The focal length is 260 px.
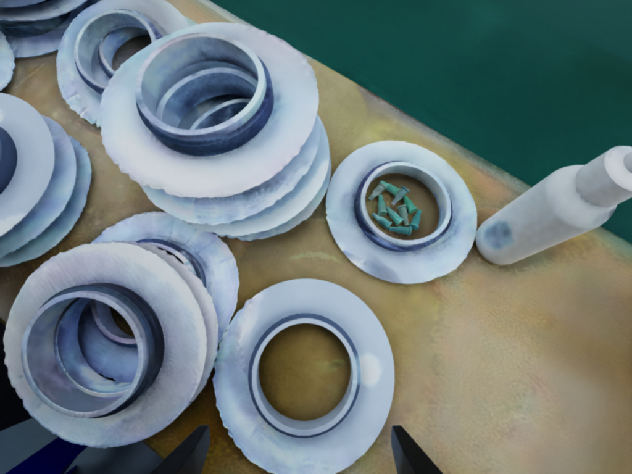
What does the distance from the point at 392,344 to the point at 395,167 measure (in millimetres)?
124

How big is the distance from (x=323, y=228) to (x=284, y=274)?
4.3cm

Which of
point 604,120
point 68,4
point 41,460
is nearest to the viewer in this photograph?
point 68,4

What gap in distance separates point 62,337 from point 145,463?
82.0 cm

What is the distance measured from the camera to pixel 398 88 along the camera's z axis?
0.837 ft

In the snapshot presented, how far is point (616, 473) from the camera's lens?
15.9 cm

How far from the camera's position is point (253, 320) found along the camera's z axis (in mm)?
169

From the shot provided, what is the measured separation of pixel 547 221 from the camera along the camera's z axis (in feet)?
0.447

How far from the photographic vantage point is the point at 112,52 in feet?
0.713

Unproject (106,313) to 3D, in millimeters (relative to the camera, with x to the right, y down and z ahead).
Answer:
(-132, 48, 164)

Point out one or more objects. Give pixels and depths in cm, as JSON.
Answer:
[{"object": "white ring", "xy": [68, 336], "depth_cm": 15.0}, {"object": "white glue bottle", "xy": [538, 208], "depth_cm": 13.8}, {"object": "single ring", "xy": [448, 242], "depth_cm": 18.7}]

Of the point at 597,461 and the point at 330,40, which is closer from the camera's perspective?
the point at 597,461

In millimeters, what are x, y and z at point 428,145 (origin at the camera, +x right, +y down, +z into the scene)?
(91, -74, 211)

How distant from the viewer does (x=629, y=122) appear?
10.07 inches

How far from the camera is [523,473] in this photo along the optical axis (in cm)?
15.7

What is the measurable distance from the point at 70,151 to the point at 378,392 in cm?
25.8

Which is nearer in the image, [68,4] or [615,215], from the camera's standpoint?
[68,4]

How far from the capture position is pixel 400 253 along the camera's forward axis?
0.184 m
